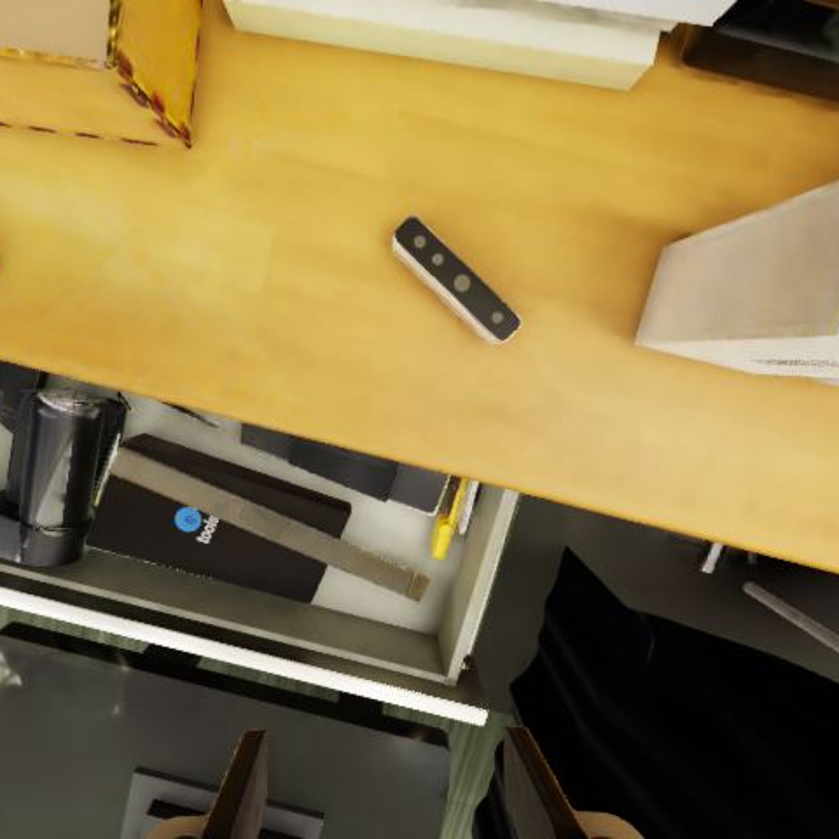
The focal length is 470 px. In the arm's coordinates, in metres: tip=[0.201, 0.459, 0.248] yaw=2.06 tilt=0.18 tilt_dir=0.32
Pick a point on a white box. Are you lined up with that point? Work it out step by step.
White box: at (752, 282)
Going straight down, the gripper lands at: (382, 482)
Error right in the picture ≈ 0.146 m
Error up in the picture ≈ 0.143 m
Picture right, in the arm's axes = (cos(yaw), sin(yaw)) = (cos(2.06), sin(2.06)) = (-0.470, 0.883)
Picture up, in the arm's axes = (-sin(yaw), cos(yaw)) = (-0.883, -0.470)
Move = error right × picture right + error up × picture up = 0.146 × (-0.470, 0.883) + 0.143 × (-0.883, -0.470) = (-0.195, 0.062) m
Target = tip + move = (0.201, 0.459) + (-0.195, 0.062) = (0.006, 0.521) m
Length of the move = √((-0.195)² + 0.062²) = 0.205 m
Lined up (within 0.02 m)? 0.205 ≥ 0.02, so no
